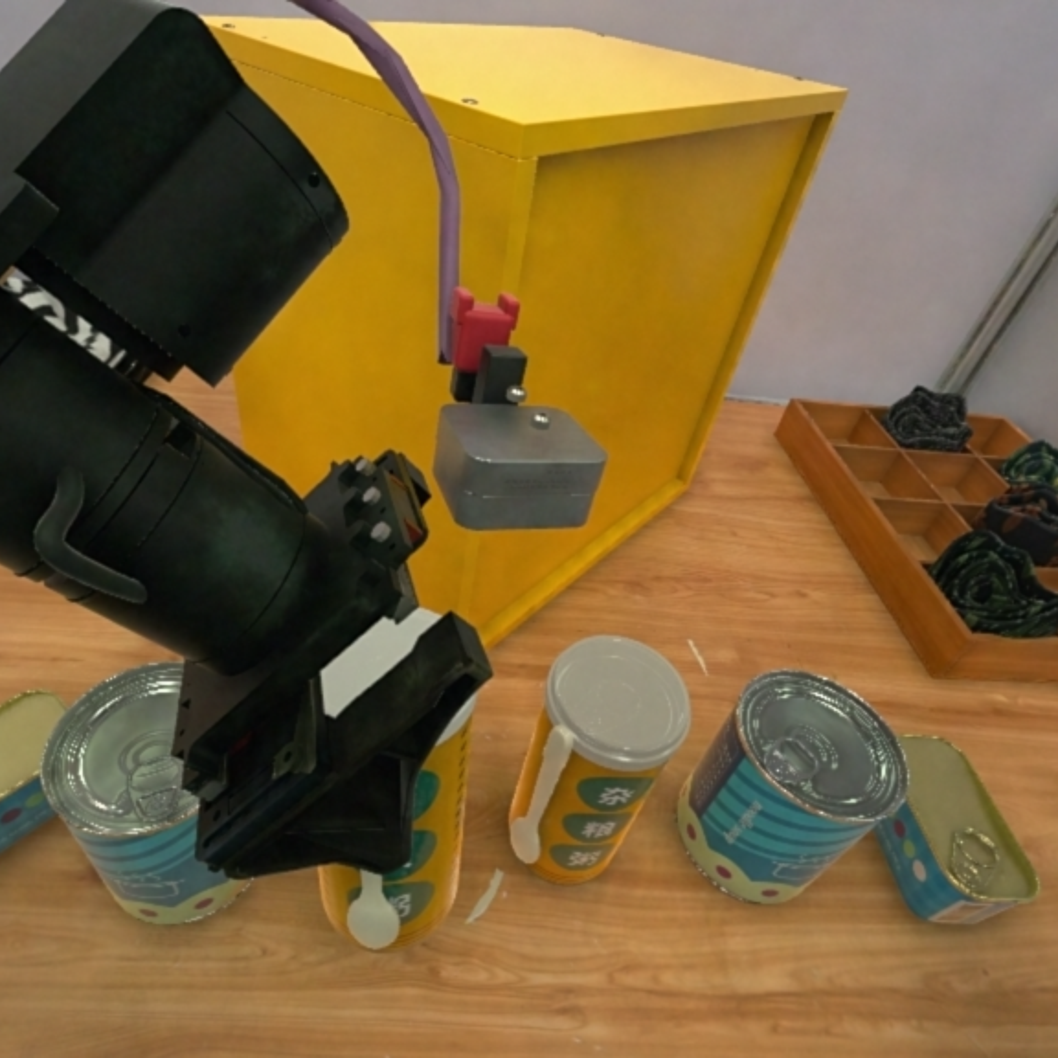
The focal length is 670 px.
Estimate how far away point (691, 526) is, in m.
0.64
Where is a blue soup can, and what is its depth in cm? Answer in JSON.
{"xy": [776, 820], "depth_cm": 33.3}
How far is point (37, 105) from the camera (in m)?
0.13
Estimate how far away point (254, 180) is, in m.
0.15
